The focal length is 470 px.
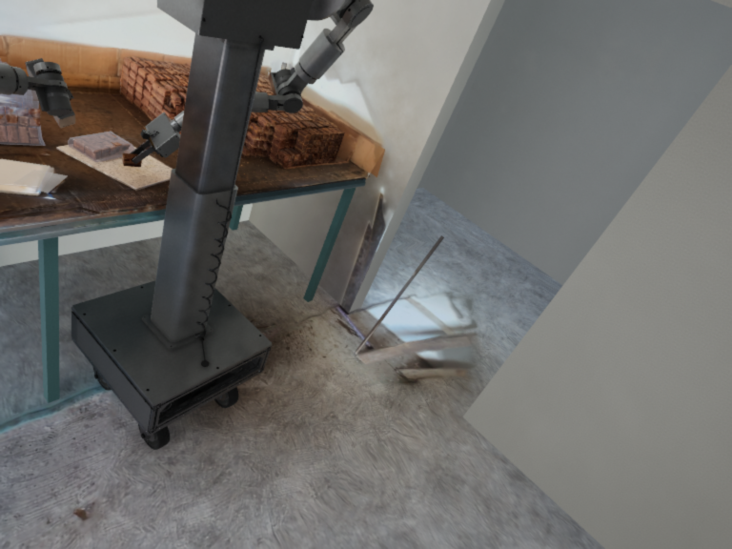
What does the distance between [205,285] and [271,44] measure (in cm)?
82.3

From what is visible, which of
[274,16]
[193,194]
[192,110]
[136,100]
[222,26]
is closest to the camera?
[222,26]

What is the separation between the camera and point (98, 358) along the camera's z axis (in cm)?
165.9

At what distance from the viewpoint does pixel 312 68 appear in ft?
5.382

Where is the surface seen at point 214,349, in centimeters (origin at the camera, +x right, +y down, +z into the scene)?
(-56.7, 28.1, 175.7)

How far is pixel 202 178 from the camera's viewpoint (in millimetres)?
1345

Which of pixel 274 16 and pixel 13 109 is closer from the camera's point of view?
pixel 274 16

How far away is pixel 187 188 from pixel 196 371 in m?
0.659

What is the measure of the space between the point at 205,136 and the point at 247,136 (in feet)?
2.691

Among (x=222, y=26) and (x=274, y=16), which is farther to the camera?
(x=274, y=16)

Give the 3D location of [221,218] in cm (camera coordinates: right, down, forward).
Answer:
(-45.9, -17.7, 148.8)

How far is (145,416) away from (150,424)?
0.030 metres

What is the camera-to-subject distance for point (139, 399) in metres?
1.543

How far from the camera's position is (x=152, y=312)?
5.619 feet

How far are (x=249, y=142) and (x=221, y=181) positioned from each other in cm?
72.9

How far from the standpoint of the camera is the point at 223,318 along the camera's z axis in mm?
1895

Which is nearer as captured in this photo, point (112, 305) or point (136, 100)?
point (112, 305)

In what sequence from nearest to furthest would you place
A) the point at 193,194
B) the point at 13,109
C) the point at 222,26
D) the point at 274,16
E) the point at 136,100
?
the point at 222,26 → the point at 274,16 → the point at 193,194 → the point at 13,109 → the point at 136,100

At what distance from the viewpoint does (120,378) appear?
1.590 meters

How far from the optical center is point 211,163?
1328mm

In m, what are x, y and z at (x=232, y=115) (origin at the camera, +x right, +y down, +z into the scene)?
(-0.367, -0.435, 1.282)

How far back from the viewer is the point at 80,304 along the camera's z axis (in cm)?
169.9

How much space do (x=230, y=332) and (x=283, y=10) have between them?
1.167 meters
